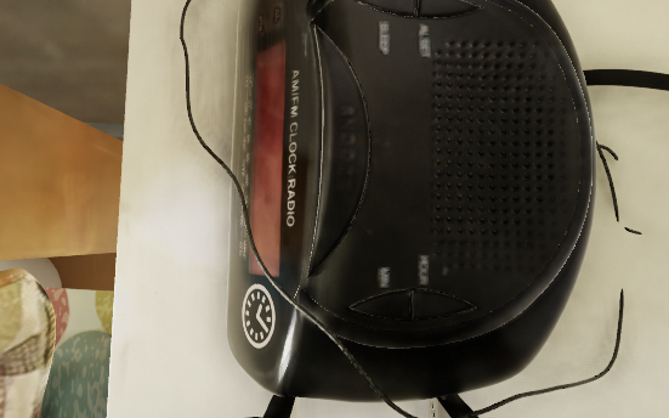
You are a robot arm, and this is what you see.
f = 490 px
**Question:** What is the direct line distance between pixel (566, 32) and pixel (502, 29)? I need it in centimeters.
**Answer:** 2.4 centimeters

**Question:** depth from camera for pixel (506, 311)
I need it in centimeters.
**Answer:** 12.4 centimeters

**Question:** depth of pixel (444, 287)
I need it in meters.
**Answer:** 0.123 meters

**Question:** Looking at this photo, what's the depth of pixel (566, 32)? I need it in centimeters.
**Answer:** 13.7 centimeters

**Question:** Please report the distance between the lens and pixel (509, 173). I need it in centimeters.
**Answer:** 12.5 centimeters

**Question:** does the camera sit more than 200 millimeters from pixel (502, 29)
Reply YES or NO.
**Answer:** NO

